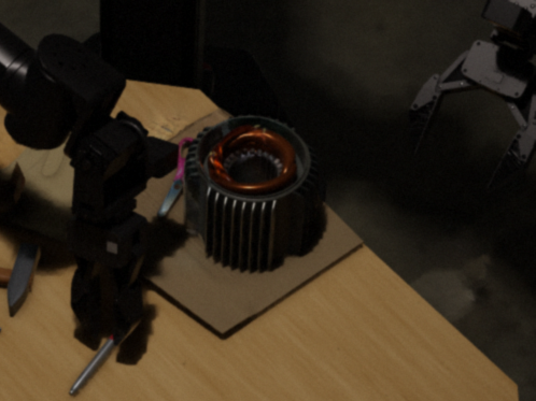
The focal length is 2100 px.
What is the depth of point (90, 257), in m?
2.44
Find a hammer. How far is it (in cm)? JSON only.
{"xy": [23, 283], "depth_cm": 257.8}
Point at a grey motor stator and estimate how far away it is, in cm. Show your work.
Position in the image: (230, 182)
Endpoints: (251, 115), (251, 265)
Span in pixels = 265 - 115 = 150 px
Real span ≈ 18.7 cm
Depth = focal length × real span / span in pixels = 2100 × 18.7 / 150 = 261.8 cm
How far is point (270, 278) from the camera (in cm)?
261.0
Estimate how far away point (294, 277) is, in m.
2.61
